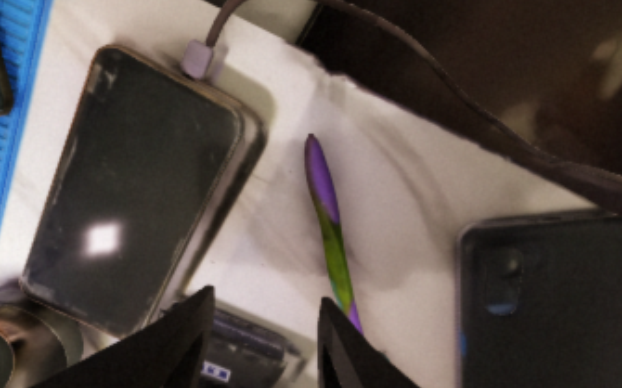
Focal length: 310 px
closer to camera (the surface at [214, 73] vs the surface at [474, 270]): surface at [214, 73]
the surface at [149, 229]–the surface at [515, 314] distance (millimetres): 196
the surface at [149, 229] z distance from camera (millimetres): 153
3D distance between the surface at [179, 323] and the surface at [52, 240] (millimetres): 134
